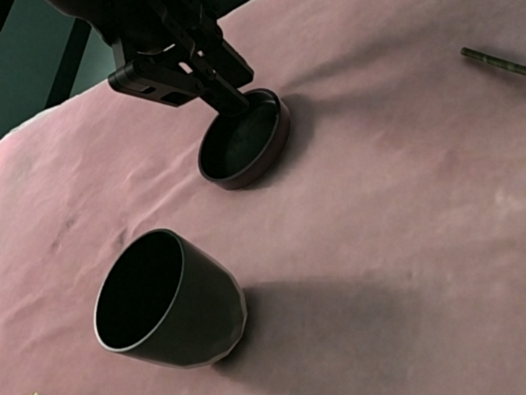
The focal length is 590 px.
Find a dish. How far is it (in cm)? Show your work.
Position in the image: (255, 148)
Edges: (206, 179), (282, 103)
Span in the image = √((282 - 206)² + (179 - 103)²) = 107 px
True span ≈ 8.1 cm
Distance = focal length · true span / span in the image = 590 · 8.1 / 107 = 44.7 cm
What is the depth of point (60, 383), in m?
0.48
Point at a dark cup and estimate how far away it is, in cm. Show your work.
Position in the image: (143, 289)
Edges: (104, 279), (244, 322)
Span in the image = √((244 - 104)² + (322 - 279)²) = 146 px
True span ≈ 9.1 cm
Distance = focal length · true span / span in the image = 590 · 9.1 / 146 = 36.8 cm
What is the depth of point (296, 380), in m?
0.34
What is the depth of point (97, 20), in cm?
35.7
